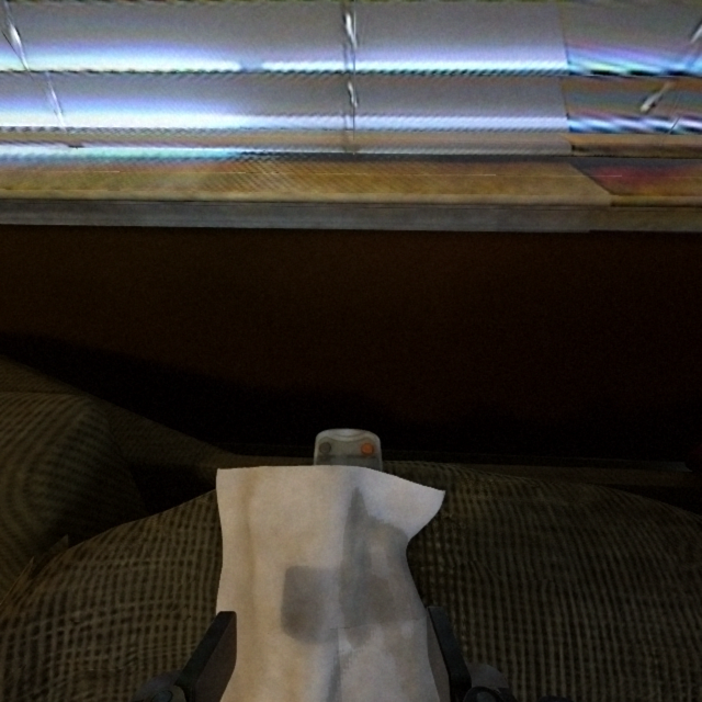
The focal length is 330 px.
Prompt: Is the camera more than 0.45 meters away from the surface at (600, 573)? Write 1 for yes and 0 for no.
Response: 0

